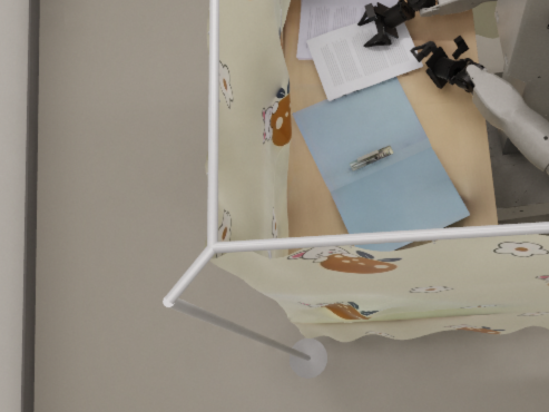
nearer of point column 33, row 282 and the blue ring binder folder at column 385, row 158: The blue ring binder folder at column 385, row 158
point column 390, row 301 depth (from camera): 167 centimeters
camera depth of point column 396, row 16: 215 centimeters
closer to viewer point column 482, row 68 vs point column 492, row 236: Point column 492, row 236
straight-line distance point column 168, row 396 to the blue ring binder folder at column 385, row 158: 129 centimeters
